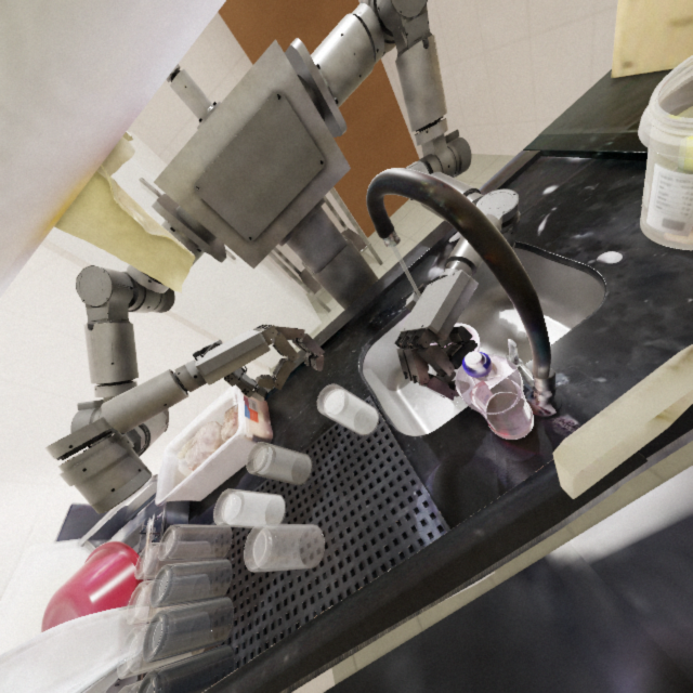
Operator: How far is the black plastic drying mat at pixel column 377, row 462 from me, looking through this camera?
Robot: 47.6 cm.
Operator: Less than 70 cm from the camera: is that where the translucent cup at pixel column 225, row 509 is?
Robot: Yes.
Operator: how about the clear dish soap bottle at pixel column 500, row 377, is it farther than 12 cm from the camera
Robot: Yes.
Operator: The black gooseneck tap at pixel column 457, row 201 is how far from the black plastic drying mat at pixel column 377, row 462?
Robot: 43.0 cm.
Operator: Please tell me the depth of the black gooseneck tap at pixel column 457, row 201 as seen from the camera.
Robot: 19.5 cm.
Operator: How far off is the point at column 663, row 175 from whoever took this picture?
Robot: 33.1 cm.
